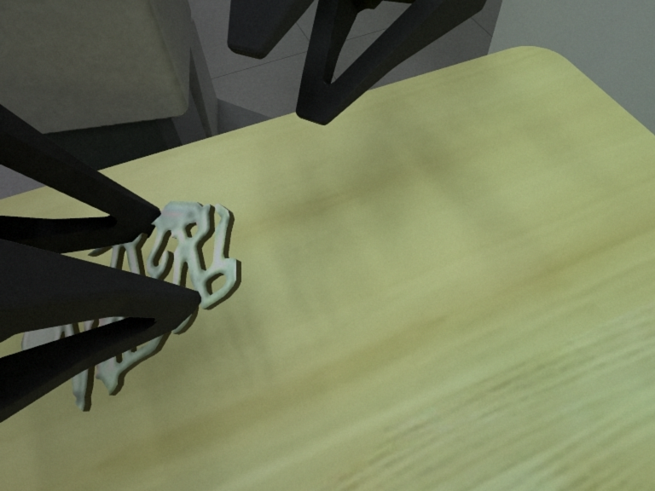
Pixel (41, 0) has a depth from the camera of 10.7 in.
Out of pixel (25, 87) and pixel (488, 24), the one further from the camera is pixel (488, 24).
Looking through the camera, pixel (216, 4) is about 72.1 in away.
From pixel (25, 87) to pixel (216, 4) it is 69.0 in.
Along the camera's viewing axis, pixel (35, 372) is 4.8 in out.
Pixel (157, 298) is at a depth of 5.1 in.
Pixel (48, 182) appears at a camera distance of 5.5 in.
